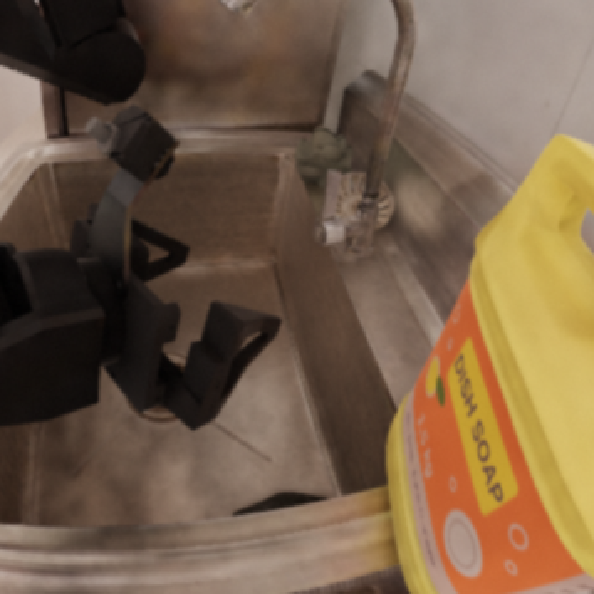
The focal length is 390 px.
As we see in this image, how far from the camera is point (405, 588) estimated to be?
0.918 feet

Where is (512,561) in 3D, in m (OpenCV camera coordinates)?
(0.066, 0.091, 0.097)

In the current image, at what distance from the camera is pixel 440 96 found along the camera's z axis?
40.3 centimetres

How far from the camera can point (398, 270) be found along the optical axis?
396mm

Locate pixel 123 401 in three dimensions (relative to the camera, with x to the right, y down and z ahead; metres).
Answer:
(-0.241, 0.140, 0.495)

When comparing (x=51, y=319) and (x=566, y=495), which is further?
(x=51, y=319)

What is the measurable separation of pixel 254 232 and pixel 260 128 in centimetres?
18.2

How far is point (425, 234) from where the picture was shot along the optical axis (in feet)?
1.266

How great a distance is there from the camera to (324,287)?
442 mm

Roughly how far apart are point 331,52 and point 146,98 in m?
0.310

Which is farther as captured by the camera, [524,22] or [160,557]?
[524,22]

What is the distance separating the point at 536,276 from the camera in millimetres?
117

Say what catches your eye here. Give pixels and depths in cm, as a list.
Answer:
- yellow dish soap bottle (573,470): 7.7 cm
- grey green cloth (309,165): 49.3 cm

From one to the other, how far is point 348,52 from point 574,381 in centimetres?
77.4

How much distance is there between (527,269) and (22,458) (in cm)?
54.9

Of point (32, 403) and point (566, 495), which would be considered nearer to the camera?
point (566, 495)

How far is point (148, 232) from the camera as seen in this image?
0.860 feet

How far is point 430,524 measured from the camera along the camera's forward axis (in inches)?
6.25
